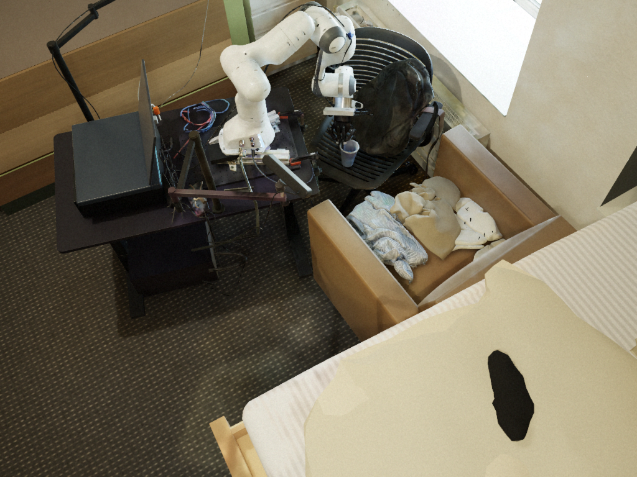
**How far is the open laptop @ (118, 169) away from the white cloth @ (485, 224)? No need to be exact.**
1.5 metres

**Report the depth value at the open laptop @ (118, 169). No need to be exact.**
2.4 metres

**Which has the larger distance to the camera, the white cloth @ (485, 224) or the spot at (629, 157)?**
The white cloth @ (485, 224)

**Say the depth of the spot at (385, 51). No need to be exact.**
2.7 metres

**Need depth of the spot at (388, 333) from the camera. No need to be exact.**
1.6 metres

**Camera distance of the spot at (404, 42)? No need to be exact.**
2.7 metres

